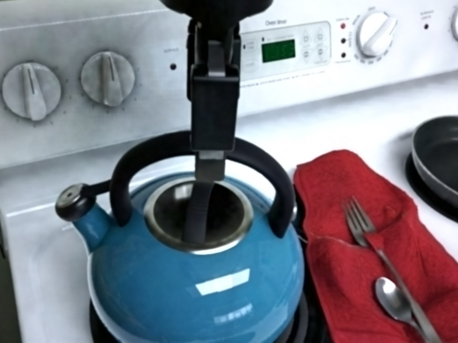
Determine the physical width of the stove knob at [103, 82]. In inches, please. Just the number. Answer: 2.0
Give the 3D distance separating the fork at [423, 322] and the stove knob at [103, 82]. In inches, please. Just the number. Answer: 15.4
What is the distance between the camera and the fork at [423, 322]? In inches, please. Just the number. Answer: 18.6
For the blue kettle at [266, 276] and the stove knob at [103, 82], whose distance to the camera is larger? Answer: stove knob
